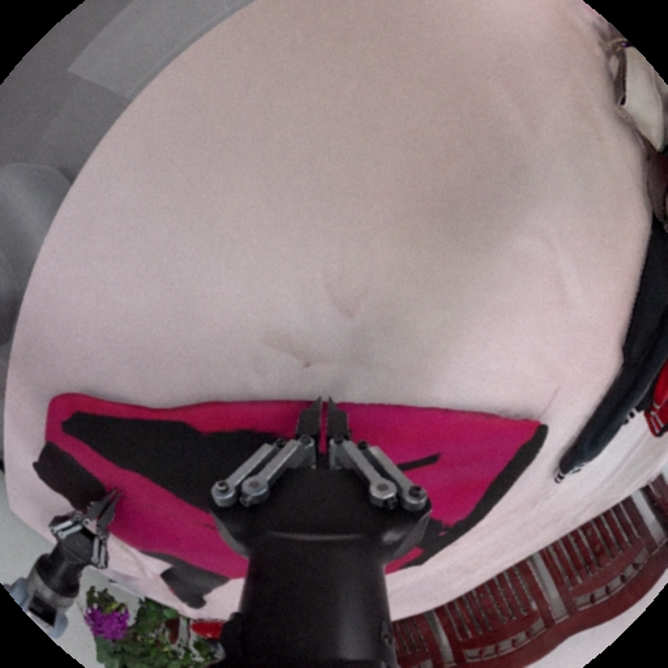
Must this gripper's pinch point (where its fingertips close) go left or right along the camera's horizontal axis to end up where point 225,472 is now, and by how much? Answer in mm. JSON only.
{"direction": "left", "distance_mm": 95}

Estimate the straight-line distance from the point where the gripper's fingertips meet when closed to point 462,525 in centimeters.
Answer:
33.3

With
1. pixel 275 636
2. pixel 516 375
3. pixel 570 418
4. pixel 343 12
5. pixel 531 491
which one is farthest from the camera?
pixel 531 491

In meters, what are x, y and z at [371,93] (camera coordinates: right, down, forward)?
(0.022, -0.141, 0.126)

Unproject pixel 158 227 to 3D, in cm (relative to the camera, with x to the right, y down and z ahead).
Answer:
(-11.1, -6.7, 15.0)

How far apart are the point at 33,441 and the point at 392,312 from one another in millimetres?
499

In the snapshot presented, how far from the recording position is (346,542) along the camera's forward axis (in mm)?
74

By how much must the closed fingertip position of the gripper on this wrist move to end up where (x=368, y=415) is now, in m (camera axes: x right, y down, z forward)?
(0.034, 0.015, 0.005)

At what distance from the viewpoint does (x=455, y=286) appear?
182 millimetres

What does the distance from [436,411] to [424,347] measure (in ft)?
0.21

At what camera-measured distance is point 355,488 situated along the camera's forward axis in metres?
0.11

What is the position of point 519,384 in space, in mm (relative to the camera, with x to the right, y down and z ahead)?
(174, 47, 227)

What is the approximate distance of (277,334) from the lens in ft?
0.62

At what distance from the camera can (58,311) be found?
16.2cm

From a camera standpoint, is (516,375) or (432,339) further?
(516,375)

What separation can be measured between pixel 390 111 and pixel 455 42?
0.08 metres

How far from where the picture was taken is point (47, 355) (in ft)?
0.58

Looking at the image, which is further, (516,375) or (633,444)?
(633,444)

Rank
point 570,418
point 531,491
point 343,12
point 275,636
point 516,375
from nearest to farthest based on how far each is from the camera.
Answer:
1. point 275,636
2. point 343,12
3. point 516,375
4. point 570,418
5. point 531,491

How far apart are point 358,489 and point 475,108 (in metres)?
0.23

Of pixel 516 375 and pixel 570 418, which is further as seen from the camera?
pixel 570 418

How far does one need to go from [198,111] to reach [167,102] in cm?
2.6

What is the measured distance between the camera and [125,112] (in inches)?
4.45

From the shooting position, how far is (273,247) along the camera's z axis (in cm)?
16.3

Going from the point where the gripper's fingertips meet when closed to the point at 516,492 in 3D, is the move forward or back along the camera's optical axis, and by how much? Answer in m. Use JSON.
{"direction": "forward", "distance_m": 0.134}

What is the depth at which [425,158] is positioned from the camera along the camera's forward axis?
5.70 inches

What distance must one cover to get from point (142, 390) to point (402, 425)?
0.718ft
